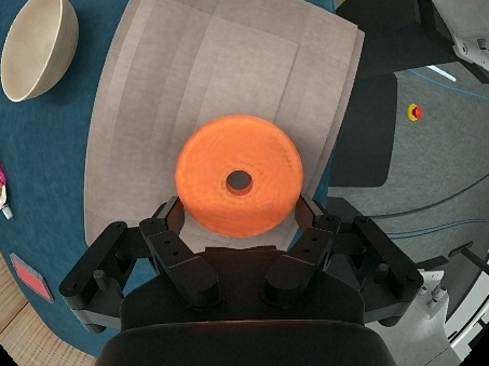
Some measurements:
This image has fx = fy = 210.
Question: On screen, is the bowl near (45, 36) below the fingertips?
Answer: no

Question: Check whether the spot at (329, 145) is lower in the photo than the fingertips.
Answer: no

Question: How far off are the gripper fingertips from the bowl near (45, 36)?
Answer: 29.3 centimetres

